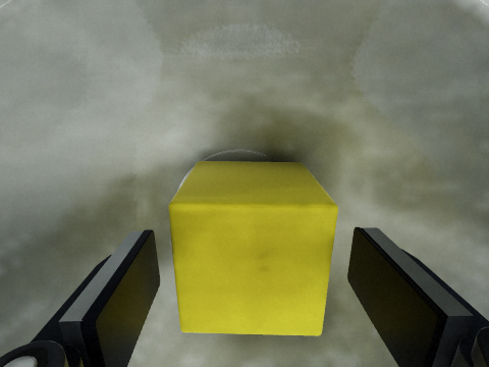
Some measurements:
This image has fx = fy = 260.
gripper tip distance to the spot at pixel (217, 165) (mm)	39
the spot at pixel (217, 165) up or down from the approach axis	up
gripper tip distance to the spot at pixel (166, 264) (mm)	60
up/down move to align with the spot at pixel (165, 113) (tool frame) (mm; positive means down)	-44
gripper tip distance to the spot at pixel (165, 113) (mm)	57
